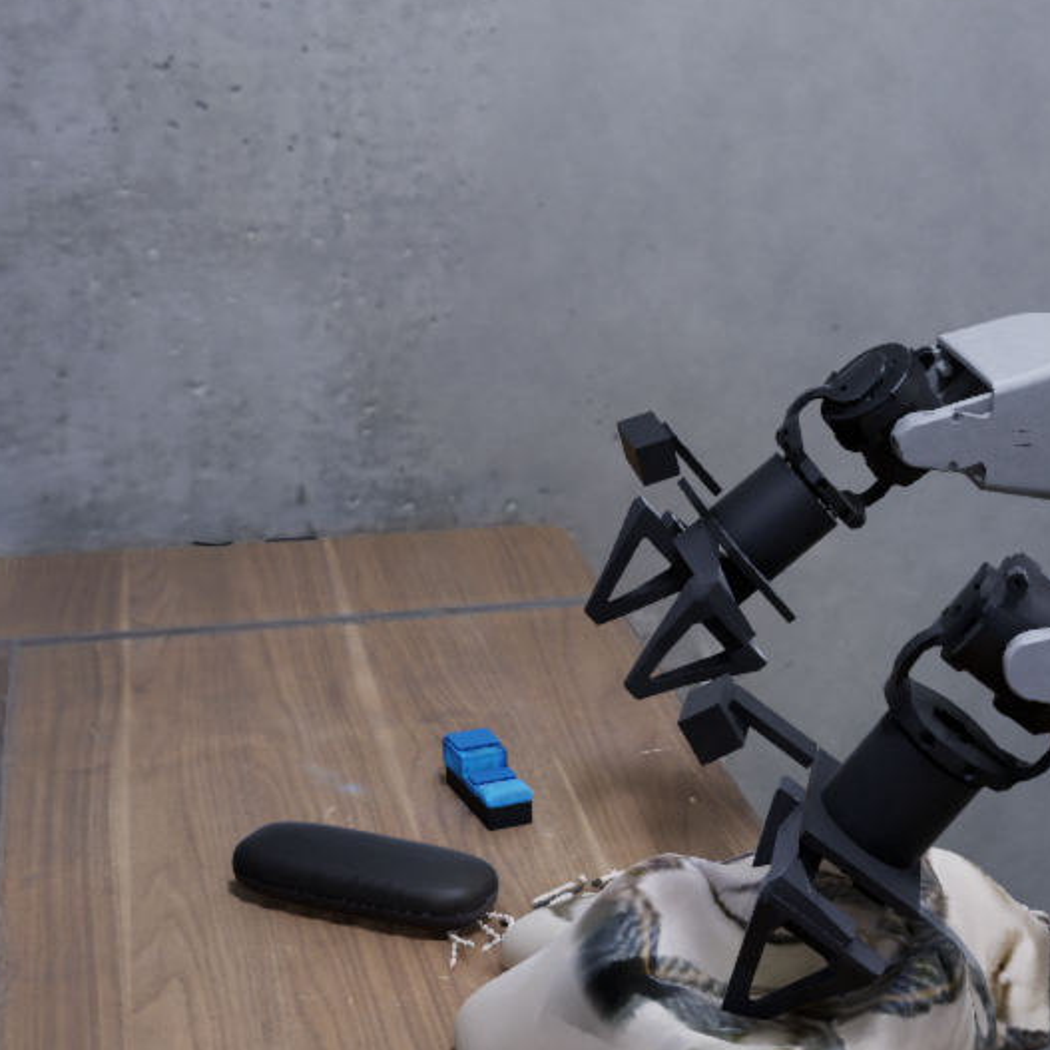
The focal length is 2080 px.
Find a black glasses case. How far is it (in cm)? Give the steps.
Location: (315, 879)
Edge pixels: (234, 850), (496, 900)
Span in pixels = √((496 - 234)² + (900 - 850)²) = 267 px
Actual span ≈ 15.9 cm
Distance from the camera = focal length · actual span / span in pixels = 2080 · 15.9 / 267 = 123.9 cm
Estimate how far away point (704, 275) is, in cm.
189.2
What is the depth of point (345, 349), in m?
1.829
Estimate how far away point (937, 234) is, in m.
1.938
